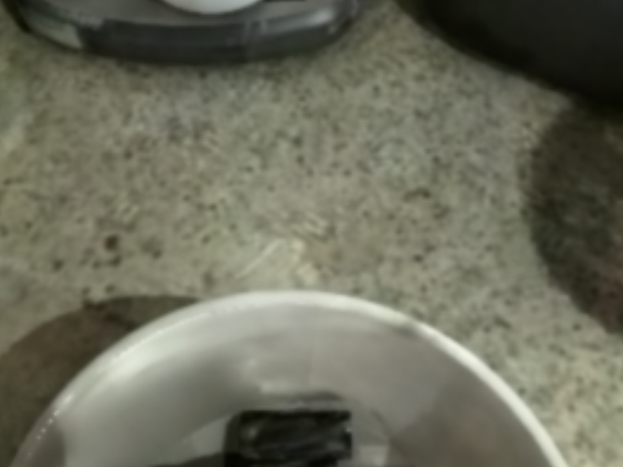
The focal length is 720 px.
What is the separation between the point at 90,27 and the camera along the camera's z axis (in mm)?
319

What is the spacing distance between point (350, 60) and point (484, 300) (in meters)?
0.128

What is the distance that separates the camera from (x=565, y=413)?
27.4 cm

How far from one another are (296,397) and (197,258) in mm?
79

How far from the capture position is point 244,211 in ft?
0.999

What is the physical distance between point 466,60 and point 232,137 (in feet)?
0.375

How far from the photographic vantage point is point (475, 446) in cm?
21.5

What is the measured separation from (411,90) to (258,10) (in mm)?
77

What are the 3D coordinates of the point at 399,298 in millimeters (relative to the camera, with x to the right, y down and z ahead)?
(35, 27, 291)

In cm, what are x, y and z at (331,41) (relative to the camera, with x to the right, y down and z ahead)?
(0.8, -8.5, 33.9)

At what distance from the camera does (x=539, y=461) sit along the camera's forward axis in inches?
7.55

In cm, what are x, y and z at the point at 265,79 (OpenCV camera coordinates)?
(-2.1, -6.8, 33.5)

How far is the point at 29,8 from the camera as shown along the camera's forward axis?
1.058 ft

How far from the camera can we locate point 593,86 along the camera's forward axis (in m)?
0.326

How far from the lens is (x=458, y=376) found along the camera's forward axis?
0.670 ft

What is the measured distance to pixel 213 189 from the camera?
30.8 cm
